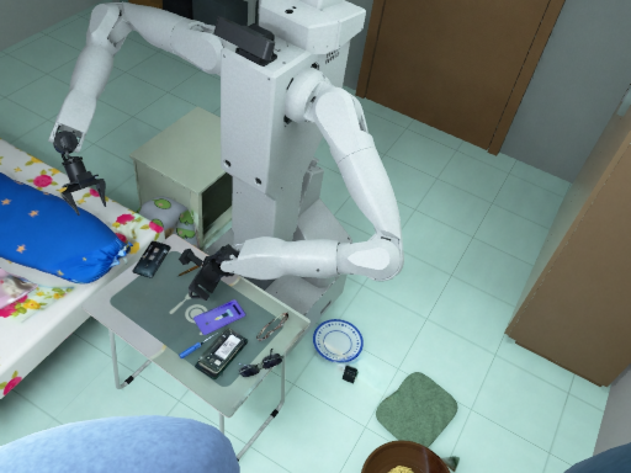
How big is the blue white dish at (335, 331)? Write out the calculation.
Real size ≈ 21.1 cm
Opposite edges: (313, 341), (363, 341)
Size in the image = 363 − 313 = 50 px
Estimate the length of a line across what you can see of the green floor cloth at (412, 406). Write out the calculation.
Real size ≈ 22.5 cm
Opposite edges: (395, 391), (441, 432)
Size in the image = √((441 − 395)² + (432 − 391)²) = 62 px
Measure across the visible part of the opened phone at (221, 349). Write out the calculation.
Real size ≈ 13.9 cm
Opposite edges: (207, 366), (237, 332)
Size in the image = √((237 − 207)² + (366 − 332)²) = 45 px
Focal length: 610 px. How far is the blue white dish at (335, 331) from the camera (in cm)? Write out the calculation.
Distance = focal length × real size ÷ size in the image = 610 × 21.1 ÷ 50 = 257.4 cm
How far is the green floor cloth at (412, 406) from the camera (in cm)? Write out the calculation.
Distance = focal length × real size ÷ size in the image = 610 × 22.5 ÷ 62 = 221.4 cm
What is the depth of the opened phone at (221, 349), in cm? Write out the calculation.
Distance = focal length × real size ÷ size in the image = 610 × 13.9 ÷ 45 = 188.4 cm
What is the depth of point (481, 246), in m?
2.985
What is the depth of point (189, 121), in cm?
279.4
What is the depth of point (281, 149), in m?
1.791
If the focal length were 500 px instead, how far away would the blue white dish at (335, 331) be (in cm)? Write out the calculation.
Distance = focal length × real size ÷ size in the image = 500 × 21.1 ÷ 50 = 211.0 cm
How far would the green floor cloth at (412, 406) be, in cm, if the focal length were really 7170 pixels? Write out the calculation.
Distance = focal length × real size ÷ size in the image = 7170 × 22.5 ÷ 62 = 2602.0 cm
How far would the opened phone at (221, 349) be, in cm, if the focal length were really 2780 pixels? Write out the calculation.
Distance = focal length × real size ÷ size in the image = 2780 × 13.9 ÷ 45 = 858.7 cm
